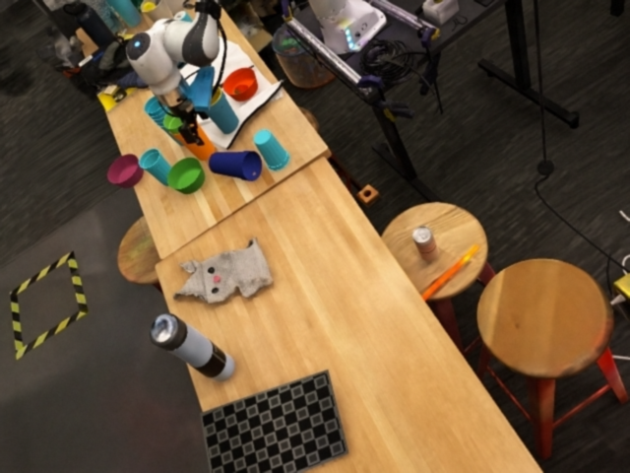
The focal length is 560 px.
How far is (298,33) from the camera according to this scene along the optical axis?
2023 millimetres

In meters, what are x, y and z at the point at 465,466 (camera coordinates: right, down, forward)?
(0.293, 0.449, 1.097)

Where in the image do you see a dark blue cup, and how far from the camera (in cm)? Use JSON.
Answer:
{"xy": [225, 160], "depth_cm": 166.1}

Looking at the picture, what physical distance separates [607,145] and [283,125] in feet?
5.023

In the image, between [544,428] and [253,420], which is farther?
[544,428]

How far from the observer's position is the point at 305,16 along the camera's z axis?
2071 millimetres

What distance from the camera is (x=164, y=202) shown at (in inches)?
69.80

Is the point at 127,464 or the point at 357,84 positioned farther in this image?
the point at 127,464

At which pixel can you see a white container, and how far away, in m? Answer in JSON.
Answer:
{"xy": [439, 15], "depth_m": 1.754}

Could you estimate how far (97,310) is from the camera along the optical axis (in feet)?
10.006

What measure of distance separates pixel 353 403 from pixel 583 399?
1150 mm

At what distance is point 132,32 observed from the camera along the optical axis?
2357mm

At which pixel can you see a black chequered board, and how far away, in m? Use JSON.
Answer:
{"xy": [292, 436], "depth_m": 1.221}

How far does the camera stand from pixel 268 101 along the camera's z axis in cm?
180.5

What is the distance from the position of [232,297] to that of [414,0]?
1170 mm

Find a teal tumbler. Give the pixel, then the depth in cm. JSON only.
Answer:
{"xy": [122, 10], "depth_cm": 229.2}

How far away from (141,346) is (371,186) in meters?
1.402

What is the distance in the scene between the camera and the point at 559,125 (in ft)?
8.455

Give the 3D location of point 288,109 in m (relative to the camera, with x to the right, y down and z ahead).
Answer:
(-0.082, -0.400, 1.777)

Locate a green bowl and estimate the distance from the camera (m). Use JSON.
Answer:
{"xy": [189, 175], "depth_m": 1.785}

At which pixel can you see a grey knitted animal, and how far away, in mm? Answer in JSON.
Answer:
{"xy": [238, 264], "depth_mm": 1499}

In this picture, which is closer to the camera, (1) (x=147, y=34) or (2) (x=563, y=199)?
(1) (x=147, y=34)

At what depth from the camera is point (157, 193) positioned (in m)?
1.805
